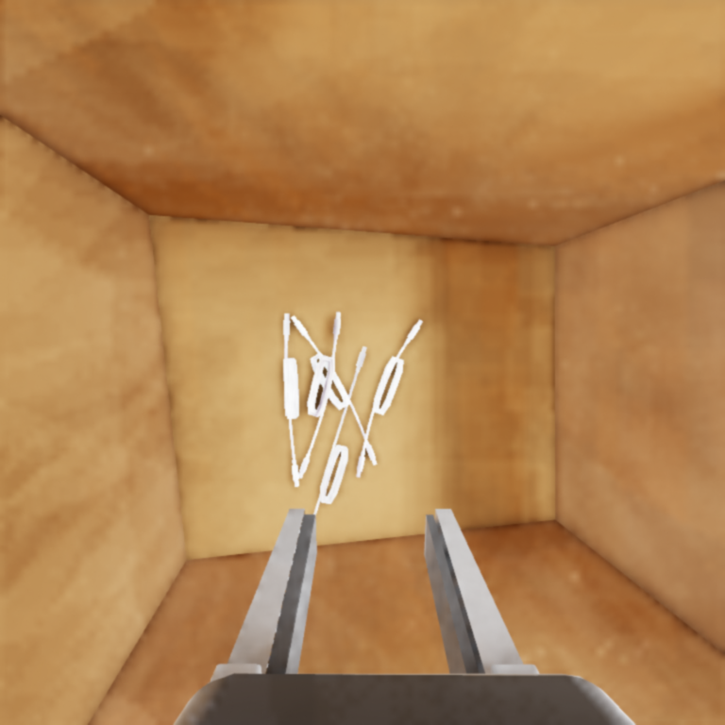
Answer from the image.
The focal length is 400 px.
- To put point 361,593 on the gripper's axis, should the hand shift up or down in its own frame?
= down
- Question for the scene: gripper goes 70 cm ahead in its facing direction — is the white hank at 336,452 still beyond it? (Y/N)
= N
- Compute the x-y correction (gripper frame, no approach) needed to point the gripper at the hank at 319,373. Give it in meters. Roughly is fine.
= left 0.05 / down 0.05
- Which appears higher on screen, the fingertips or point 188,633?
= the fingertips
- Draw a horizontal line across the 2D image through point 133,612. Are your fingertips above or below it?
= above
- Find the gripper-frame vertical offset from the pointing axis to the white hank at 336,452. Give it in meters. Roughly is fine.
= down 0.15
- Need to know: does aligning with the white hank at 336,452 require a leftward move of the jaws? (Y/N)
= Y
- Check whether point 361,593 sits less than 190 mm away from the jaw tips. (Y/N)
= N
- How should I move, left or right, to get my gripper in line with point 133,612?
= left
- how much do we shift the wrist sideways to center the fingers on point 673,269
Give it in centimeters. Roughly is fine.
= right 26
